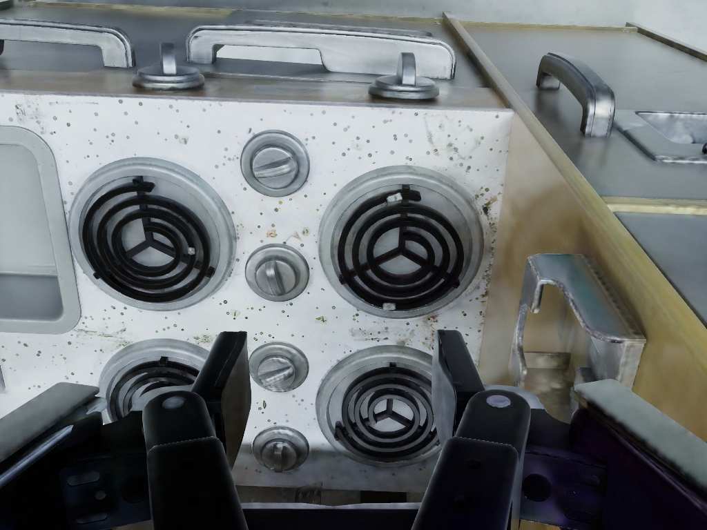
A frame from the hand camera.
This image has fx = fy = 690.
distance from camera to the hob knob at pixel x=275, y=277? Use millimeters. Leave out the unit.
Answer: 555
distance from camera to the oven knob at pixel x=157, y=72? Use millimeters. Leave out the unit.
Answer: 544
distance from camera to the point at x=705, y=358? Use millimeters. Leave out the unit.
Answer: 226
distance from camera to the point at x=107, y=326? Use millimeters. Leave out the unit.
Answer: 605
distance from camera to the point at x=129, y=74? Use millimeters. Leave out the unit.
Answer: 600
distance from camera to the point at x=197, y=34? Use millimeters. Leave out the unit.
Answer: 616
